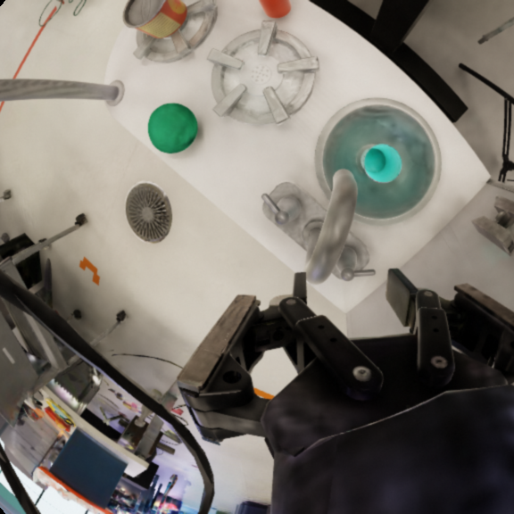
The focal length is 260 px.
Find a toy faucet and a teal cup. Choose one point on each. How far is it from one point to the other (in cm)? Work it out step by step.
Toy faucet: pixel (336, 226), depth ≈ 17.6 cm
Teal cup: pixel (380, 155), depth ≈ 34.8 cm
Offset in the image plane ≈ 16.1 cm
Depth offset = 34.8 − 17.6 = 17.2 cm
Distance = √(offset in the image plane² + depth offset²) = √(16.1² + 17.2²) = 23.6 cm
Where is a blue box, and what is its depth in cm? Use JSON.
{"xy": [87, 456], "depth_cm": 62.4}
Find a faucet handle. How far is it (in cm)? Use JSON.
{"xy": [344, 263], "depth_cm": 31.0}
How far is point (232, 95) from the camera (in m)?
0.267
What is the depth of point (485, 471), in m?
0.020
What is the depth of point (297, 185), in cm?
32.0
